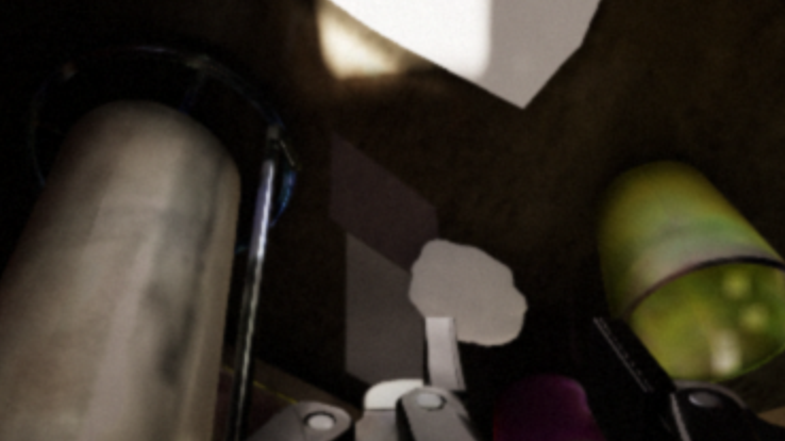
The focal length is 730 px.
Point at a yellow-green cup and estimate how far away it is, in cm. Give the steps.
Position in the image: (694, 292)
Opposite edges: (604, 190), (767, 359)
Span in the image = √((767 − 604)² + (359 − 190)²) = 235 px
Physical span ≈ 10.7 cm
Distance from the camera = focal length × physical span ÷ span in the image = 730 × 10.7 ÷ 235 = 33.2 cm
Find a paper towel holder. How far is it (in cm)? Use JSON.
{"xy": [209, 67], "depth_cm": 31.1}
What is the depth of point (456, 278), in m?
0.372
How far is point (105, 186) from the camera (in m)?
0.272
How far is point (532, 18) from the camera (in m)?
0.308
